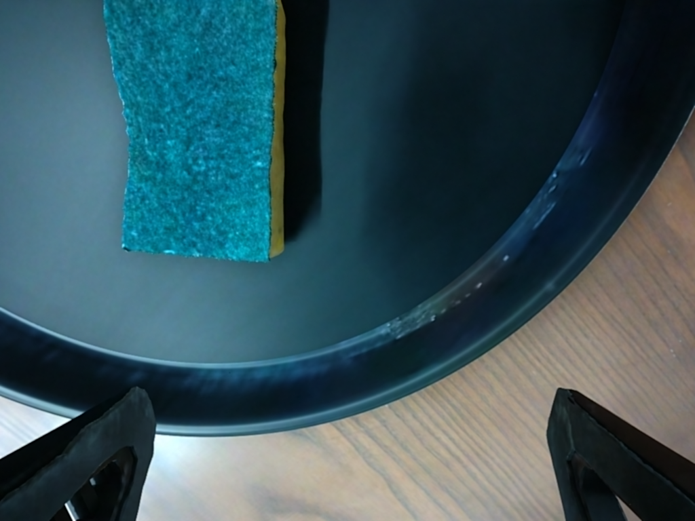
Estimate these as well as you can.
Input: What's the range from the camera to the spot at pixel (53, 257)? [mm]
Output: 188 mm.
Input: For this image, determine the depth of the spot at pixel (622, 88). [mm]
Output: 161 mm.
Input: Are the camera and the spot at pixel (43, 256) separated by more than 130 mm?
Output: Yes.
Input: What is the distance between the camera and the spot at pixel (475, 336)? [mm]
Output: 177 mm.
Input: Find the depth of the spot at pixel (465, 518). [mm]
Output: 236 mm.
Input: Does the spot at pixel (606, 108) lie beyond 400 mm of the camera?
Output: No.
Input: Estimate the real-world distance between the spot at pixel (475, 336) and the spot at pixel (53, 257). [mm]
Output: 175 mm.
